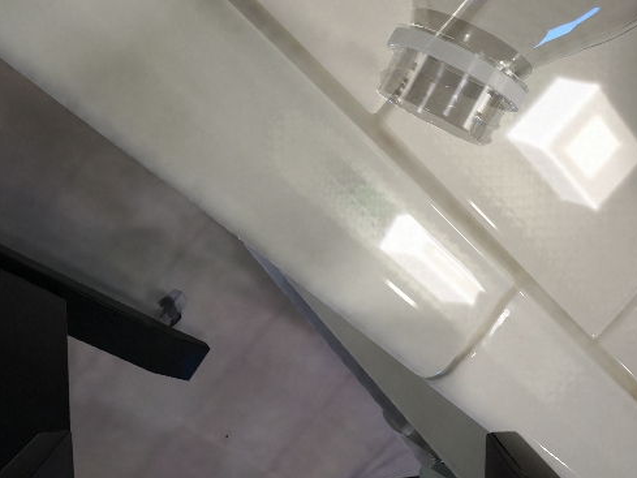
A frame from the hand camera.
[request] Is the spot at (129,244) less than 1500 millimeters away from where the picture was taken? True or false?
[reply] true
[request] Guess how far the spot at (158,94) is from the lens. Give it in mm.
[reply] 139
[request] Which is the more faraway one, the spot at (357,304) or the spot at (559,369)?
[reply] spot at (559,369)
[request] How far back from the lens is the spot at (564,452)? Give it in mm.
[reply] 225
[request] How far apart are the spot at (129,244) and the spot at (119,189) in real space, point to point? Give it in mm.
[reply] 97
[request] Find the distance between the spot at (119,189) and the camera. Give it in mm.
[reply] 1054
